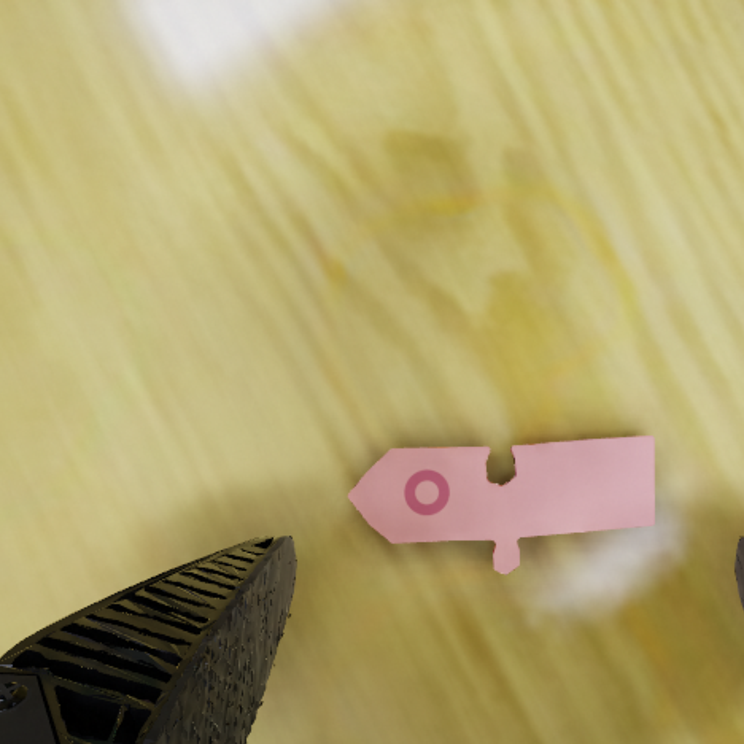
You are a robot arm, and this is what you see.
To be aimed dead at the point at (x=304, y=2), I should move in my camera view up.
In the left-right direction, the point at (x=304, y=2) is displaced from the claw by 5.0 cm left.
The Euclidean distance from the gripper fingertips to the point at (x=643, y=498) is 3.4 cm.
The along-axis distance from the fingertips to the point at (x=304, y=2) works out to 8.0 cm.
